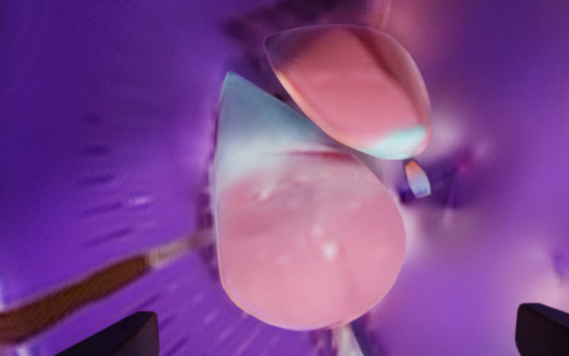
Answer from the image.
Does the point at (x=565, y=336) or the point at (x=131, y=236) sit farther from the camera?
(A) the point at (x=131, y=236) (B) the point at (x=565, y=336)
(A) the point at (x=131, y=236)
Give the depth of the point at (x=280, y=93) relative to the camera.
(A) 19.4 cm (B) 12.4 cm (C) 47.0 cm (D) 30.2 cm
(A) 19.4 cm
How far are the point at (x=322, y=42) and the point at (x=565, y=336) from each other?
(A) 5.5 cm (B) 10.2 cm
(B) 10.2 cm
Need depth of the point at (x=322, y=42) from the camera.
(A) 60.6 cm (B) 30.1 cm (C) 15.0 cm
(C) 15.0 cm
